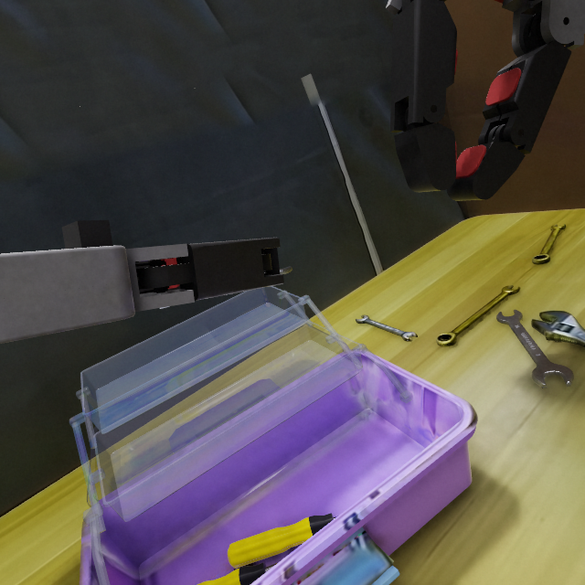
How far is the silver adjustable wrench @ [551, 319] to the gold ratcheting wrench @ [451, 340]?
about 10.7 cm
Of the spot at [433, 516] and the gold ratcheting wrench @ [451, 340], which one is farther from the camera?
the gold ratcheting wrench @ [451, 340]
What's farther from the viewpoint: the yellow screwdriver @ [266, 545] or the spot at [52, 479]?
the spot at [52, 479]
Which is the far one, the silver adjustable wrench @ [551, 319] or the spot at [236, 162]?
the spot at [236, 162]
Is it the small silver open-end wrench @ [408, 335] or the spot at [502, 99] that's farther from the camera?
the small silver open-end wrench @ [408, 335]
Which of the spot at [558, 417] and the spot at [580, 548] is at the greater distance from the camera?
the spot at [558, 417]
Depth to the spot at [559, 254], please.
about 60.2 cm
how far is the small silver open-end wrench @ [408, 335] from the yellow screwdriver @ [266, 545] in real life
about 31.4 cm
